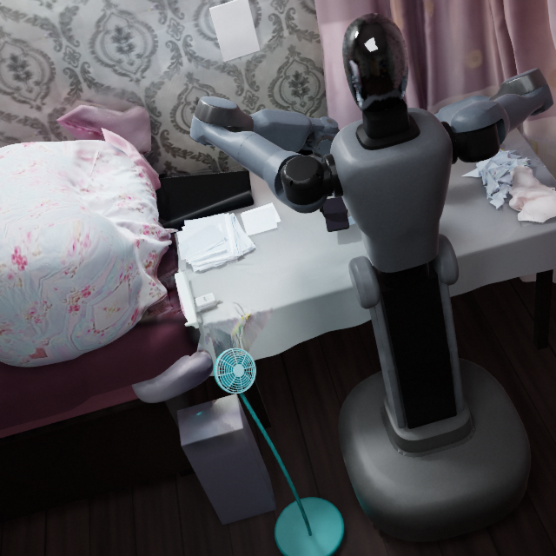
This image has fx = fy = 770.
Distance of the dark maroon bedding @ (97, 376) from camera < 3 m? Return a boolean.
true
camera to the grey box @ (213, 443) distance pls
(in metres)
around 2.25 m
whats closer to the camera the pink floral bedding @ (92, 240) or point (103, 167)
the pink floral bedding @ (92, 240)
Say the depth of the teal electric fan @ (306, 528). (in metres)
around 2.47 m
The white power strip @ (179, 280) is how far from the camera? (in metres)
around 2.33 m
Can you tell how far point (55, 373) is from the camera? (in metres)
around 2.22 m
